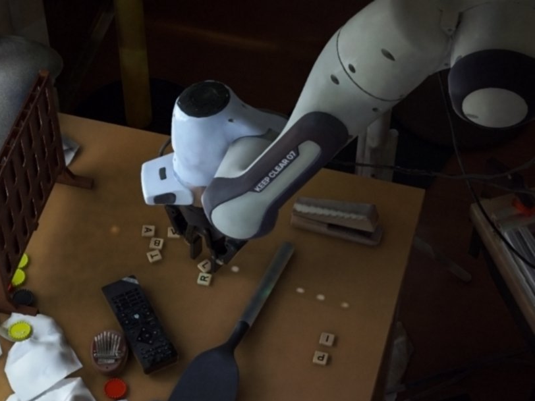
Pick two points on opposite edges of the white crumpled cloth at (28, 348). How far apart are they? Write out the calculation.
Physical size ≈ 9.4 cm
Opposite edges: (6, 361), (62, 330)
Apparent size = √((62 − 6)² + (361 − 330)²) = 64 px
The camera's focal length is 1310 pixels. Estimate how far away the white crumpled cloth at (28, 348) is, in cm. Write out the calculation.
Depth = focal length × physical size / apparent size = 1310 × 9.4 / 64 = 192.4 cm
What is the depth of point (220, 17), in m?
3.370
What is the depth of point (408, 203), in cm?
203.5
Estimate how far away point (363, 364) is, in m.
1.862
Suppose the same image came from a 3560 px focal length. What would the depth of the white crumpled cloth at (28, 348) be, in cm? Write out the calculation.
Depth = focal length × physical size / apparent size = 3560 × 9.4 / 64 = 522.9 cm
